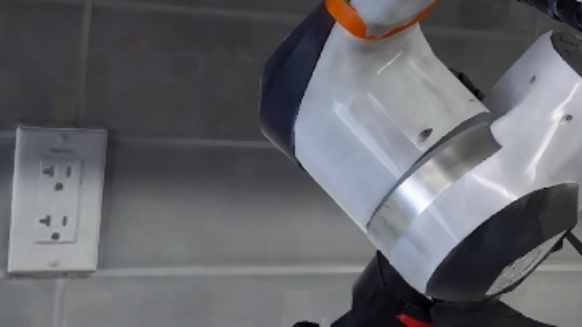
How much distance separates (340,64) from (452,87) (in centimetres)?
6.3

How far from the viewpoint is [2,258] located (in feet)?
3.43

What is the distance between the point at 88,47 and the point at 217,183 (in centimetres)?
15.5

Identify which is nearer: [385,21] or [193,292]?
[385,21]

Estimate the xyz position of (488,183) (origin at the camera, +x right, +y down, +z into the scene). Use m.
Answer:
(0.101, 0.010, 0.703)

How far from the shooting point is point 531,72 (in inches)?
29.94

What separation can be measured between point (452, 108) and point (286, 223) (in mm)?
435

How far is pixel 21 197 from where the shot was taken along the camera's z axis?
1033 millimetres

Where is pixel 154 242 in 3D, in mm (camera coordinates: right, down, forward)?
(-109, 64, 1096)

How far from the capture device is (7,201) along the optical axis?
3.406ft

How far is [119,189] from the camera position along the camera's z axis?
1074mm

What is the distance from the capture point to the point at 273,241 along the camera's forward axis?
1.14 meters

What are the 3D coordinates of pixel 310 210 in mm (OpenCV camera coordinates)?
(16, 40, 1149)

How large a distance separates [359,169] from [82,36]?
1.245ft

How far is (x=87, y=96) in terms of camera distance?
104.7 cm

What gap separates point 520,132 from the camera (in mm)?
724

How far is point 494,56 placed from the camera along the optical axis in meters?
1.19

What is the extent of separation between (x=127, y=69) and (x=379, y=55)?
0.37 meters

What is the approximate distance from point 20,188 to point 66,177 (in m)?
0.04
